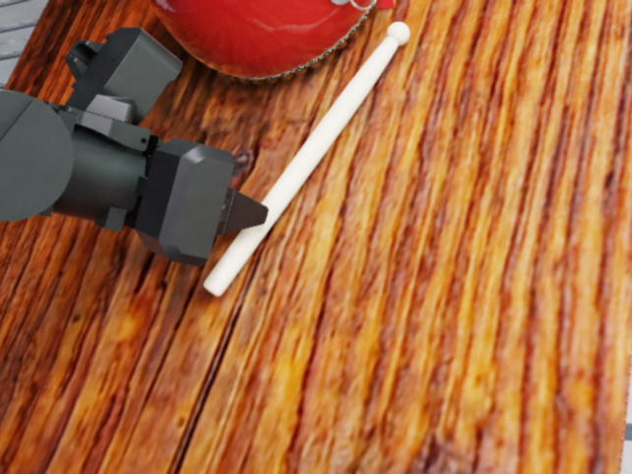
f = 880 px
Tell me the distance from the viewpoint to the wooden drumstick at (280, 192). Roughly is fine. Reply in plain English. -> Along the camera's viewing axis, the wooden drumstick at (280, 192) is 57 cm out.
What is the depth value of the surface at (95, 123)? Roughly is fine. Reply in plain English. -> Along the camera's viewing axis, the surface at (95, 123) is 48 cm out.
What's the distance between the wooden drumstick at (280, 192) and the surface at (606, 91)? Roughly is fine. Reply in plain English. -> The distance from the wooden drumstick at (280, 192) to the surface at (606, 91) is 21 cm.
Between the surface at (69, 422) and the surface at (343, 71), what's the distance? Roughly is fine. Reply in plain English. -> The segment joining the surface at (69, 422) and the surface at (343, 71) has a length of 30 cm.
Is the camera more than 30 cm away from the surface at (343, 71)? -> yes
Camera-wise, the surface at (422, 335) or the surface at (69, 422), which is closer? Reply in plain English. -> Between the surface at (422, 335) and the surface at (69, 422), the lens is nearest to the surface at (422, 335).
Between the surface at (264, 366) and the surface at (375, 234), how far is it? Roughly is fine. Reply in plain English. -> The surface at (375, 234) and the surface at (264, 366) are 10 cm apart.
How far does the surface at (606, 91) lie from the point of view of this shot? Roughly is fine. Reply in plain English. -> The camera's distance to the surface at (606, 91) comes out to 51 cm.
